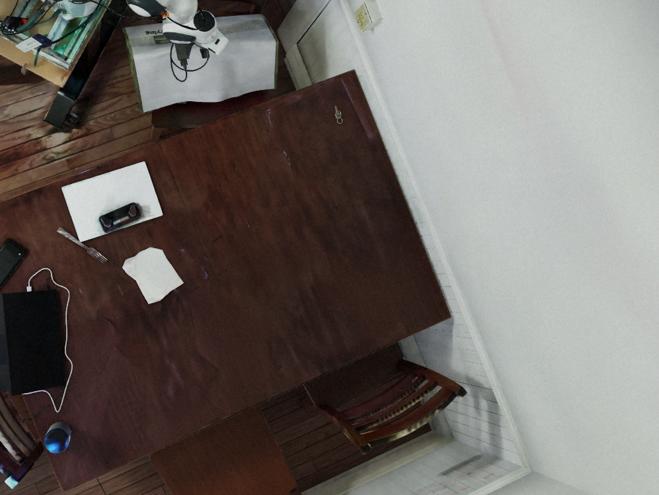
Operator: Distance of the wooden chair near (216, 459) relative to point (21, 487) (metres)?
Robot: 0.89 meters
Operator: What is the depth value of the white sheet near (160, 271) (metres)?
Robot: 3.24 meters
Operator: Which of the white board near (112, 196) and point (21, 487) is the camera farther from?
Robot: point (21, 487)
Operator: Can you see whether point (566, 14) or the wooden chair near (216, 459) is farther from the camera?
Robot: the wooden chair near (216, 459)
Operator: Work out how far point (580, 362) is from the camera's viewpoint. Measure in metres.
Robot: 2.69 meters
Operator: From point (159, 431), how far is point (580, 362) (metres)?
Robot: 1.44 meters
